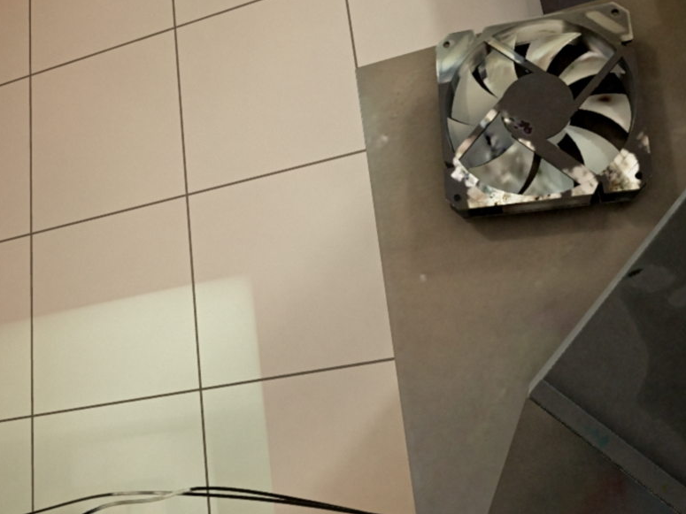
**Question:** What's the camera's distance to the computer fan near <521, 111>?
(A) 0.08 meters
(B) 0.17 meters
(C) 0.35 meters
(D) 0.73 meters
**Answer:** C

**Question:** What's the camera's distance to the spot at <173, 146>?
(A) 0.27 meters
(B) 0.81 meters
(C) 1.40 meters
(D) 0.47 meters
**Answer:** C

**Question:** What's the camera's distance to the spot at <681, 431>?
(A) 0.36 meters
(B) 0.21 meters
**Answer:** B

